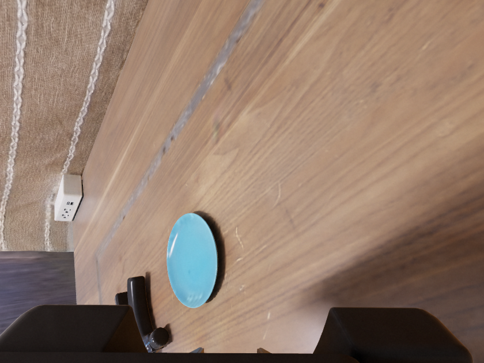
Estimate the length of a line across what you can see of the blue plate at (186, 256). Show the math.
Actual span ≈ 9.9 cm
Edges: (192, 213), (192, 307)
Span in the image = 307 - 213 = 94 px
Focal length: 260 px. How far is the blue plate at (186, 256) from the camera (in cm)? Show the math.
Distance = focal length × actual span / span in the image = 260 × 9.9 / 94 = 27.4 cm
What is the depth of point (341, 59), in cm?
17.3
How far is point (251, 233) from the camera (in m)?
0.227
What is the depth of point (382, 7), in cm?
15.5
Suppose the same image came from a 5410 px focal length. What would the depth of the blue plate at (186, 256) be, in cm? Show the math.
Distance = focal length × actual span / span in the image = 5410 × 9.9 / 94 = 569.8 cm
